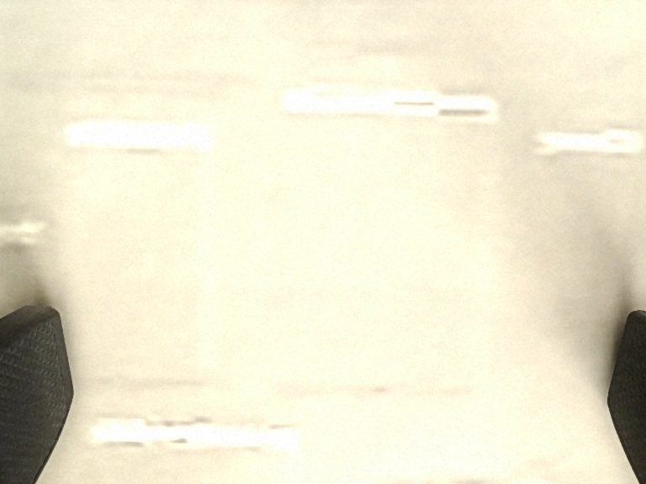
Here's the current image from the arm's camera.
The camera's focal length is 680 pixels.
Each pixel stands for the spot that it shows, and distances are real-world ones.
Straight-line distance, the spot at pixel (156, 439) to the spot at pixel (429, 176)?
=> Around 7 centimetres
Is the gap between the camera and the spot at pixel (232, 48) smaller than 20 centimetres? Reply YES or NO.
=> YES
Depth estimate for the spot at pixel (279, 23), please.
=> Around 12 centimetres
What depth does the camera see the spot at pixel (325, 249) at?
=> Around 12 centimetres
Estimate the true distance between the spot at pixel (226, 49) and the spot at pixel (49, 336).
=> Around 6 centimetres
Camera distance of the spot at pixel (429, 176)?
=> Around 12 centimetres
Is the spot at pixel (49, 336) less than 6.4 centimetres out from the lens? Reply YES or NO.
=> NO
